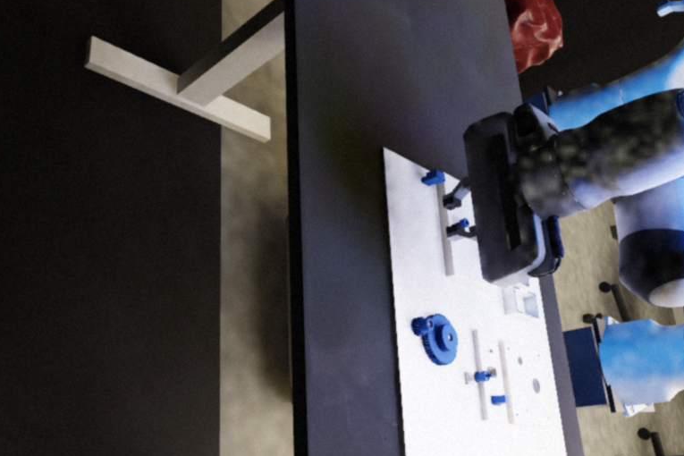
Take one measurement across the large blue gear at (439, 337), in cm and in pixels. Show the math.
True size ≈ 6.3 cm
Edge pixels: (439, 314), (439, 365)
Size in the image = 365 - 314 = 51 px
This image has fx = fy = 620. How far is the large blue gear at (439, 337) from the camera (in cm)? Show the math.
Distance = focal length · true size / size in the image = 620 · 6.3 / 51 = 76.6 cm
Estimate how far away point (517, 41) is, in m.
1.788
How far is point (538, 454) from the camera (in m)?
0.864
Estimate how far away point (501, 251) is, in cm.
68.2
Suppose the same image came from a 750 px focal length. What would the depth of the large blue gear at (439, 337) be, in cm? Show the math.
Distance = focal length · true size / size in the image = 750 · 6.3 / 51 = 92.6 cm
